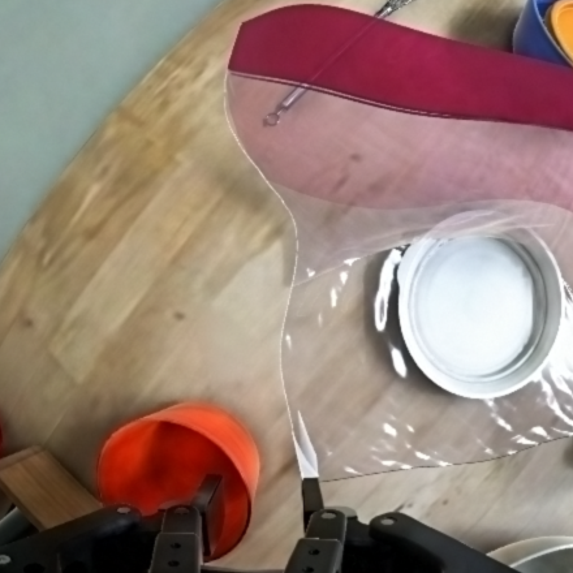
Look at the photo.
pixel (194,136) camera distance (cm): 22.4
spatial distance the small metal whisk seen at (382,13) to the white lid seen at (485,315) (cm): 19.7
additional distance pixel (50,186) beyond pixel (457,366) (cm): 4.1
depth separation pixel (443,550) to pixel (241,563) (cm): 11.4
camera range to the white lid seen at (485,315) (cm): 19.8
